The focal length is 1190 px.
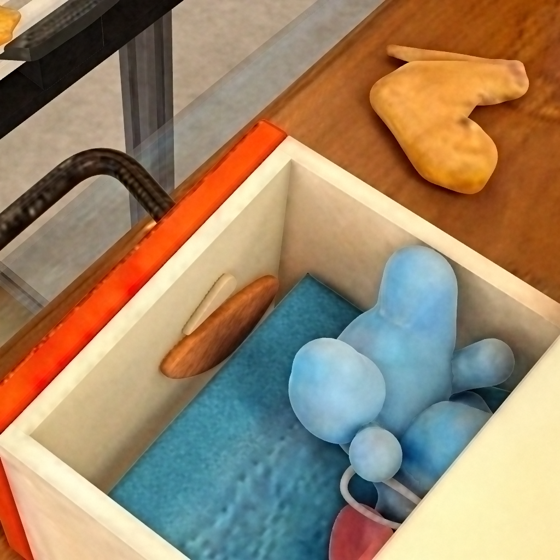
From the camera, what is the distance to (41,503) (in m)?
0.28

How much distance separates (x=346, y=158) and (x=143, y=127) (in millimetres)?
219

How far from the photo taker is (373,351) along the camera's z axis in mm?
288

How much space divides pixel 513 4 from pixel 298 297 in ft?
0.62

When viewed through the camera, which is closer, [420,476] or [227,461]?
[420,476]

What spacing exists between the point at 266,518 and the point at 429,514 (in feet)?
0.23

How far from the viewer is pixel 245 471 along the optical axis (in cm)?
30.8

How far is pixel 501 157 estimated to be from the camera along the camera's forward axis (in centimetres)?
42.6

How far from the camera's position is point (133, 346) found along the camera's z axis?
0.954 ft

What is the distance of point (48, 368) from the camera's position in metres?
0.28

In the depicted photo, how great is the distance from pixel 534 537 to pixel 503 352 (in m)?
0.06

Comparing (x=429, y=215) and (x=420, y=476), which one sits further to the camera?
(x=429, y=215)

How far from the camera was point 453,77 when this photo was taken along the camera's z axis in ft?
1.37

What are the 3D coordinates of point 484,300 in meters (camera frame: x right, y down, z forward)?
(0.052, 0.005, 0.302)

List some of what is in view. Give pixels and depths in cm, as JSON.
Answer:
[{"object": "orange toy", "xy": [437, 84], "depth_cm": 41.4}]

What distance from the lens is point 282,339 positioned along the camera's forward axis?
33.1 cm

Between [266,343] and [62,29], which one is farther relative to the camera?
[62,29]

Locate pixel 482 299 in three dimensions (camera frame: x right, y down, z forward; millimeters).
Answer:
(51, 5, 303)
